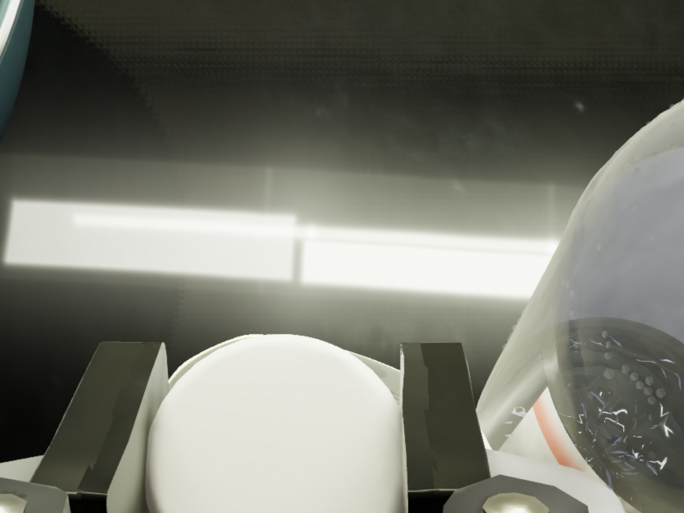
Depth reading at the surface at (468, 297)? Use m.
0.377 m
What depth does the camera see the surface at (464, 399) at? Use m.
0.112 m
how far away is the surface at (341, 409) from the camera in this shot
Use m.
0.116 m
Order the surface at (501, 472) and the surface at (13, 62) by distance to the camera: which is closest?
The surface at (501, 472)
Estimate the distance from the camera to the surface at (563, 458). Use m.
0.219 m
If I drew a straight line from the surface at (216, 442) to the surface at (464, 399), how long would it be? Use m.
0.026 m
